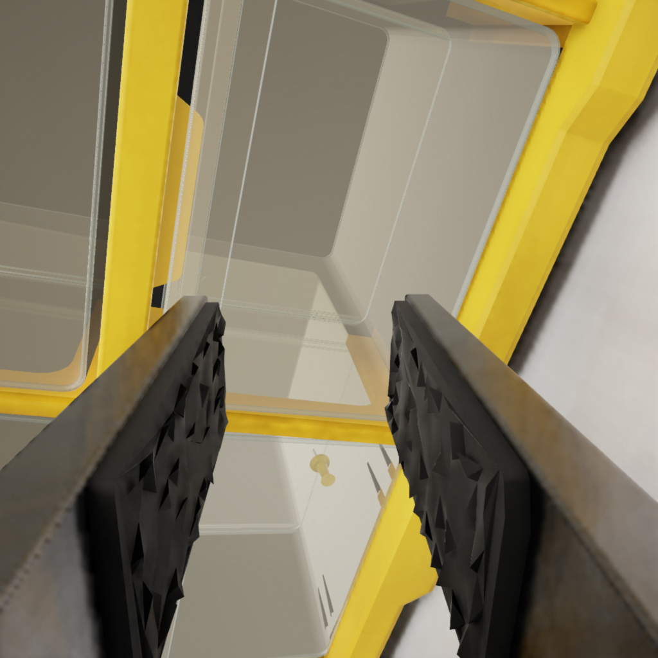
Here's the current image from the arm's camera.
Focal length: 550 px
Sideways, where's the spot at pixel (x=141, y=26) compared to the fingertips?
left by 30 mm

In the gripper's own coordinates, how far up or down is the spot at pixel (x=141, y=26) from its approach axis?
up by 56 mm

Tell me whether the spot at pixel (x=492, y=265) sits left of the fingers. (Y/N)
N

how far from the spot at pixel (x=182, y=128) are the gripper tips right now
63 mm

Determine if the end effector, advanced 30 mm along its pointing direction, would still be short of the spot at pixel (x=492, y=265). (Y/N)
Y

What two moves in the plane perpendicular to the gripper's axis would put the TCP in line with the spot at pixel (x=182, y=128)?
left by 26 mm and up by 39 mm

